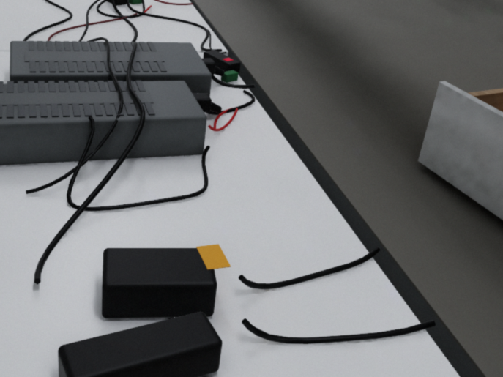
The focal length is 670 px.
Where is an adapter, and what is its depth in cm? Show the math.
Location: (164, 271)
Edges: (102, 282), (215, 280)
Apparent size = sqrt((215 - 102)^2 + (282 - 280)^2) = 113 px
Real size: about 8.3 cm
Distance from the camera = focal length * real size / apparent size = 670 * 8.3 / 113 = 49.2 cm
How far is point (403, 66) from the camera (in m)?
1.060
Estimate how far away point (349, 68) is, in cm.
102.8
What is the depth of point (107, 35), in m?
1.066
